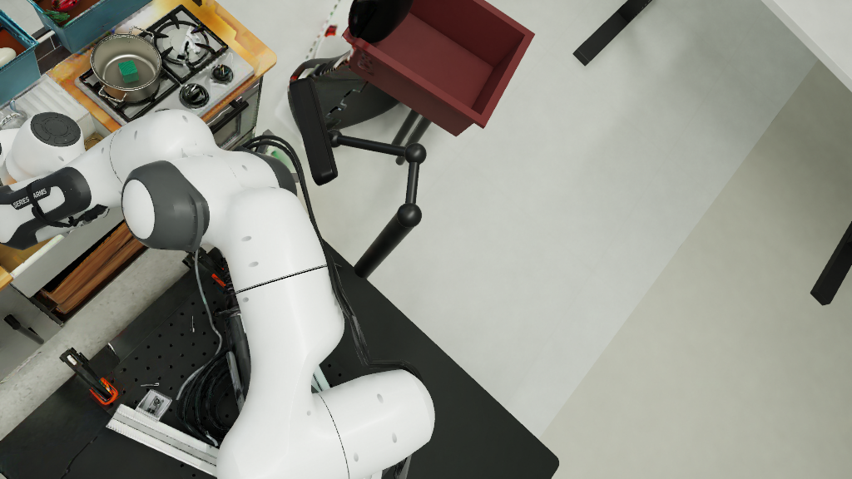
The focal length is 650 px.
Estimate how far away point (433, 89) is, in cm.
155.6
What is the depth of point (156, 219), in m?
0.720
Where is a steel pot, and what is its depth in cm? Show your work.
Position in the image: (138, 51)
Edge pixels: (118, 33), (136, 100)
Apparent size = √((136 − 118)² + (100 − 33)²) = 69 px
Physical size ≈ 13.2 cm
Depth = focal length × physical size ÷ apparent size = 650 × 13.2 ÷ 69 = 124.3 cm
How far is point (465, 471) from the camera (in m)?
1.200
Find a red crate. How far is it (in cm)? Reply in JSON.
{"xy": [452, 89], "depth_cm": 176.0}
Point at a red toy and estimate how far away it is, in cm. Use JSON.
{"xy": [66, 7], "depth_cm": 120.7}
